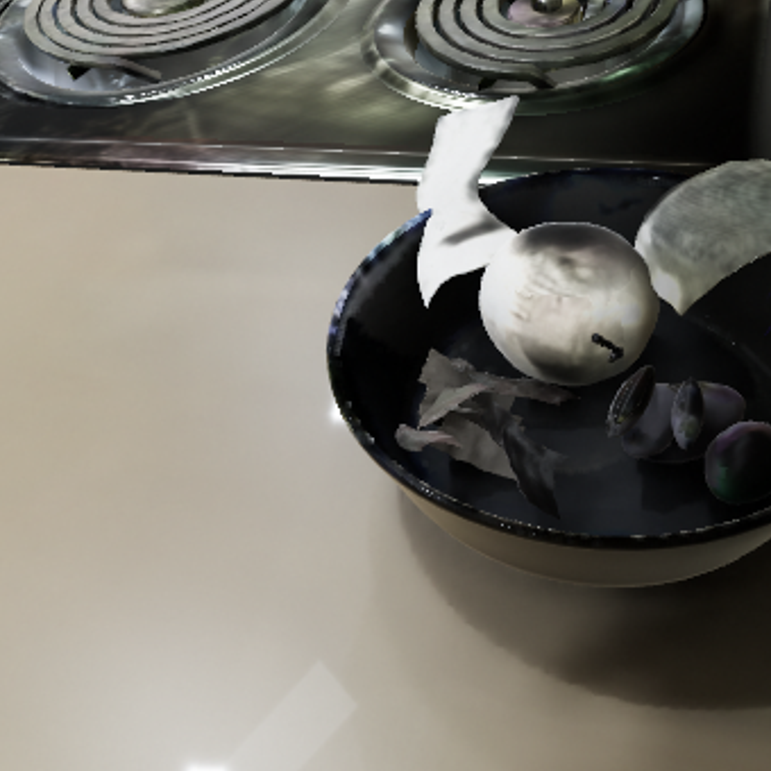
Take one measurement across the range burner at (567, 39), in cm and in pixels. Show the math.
True span ≈ 12.1 cm
Edge pixels: (420, 39), (650, 39)
Apparent span = 650 − 420 = 230 px
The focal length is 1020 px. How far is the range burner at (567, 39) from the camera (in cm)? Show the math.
Depth = focal length × true span / apparent span = 1020 × 12.1 / 230 = 53.7 cm
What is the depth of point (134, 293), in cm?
46.9
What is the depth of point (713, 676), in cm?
30.1
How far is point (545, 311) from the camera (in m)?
0.347
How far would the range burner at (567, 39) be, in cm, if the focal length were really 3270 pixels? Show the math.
Depth = focal length × true span / apparent span = 3270 × 12.1 / 230 = 172.0 cm
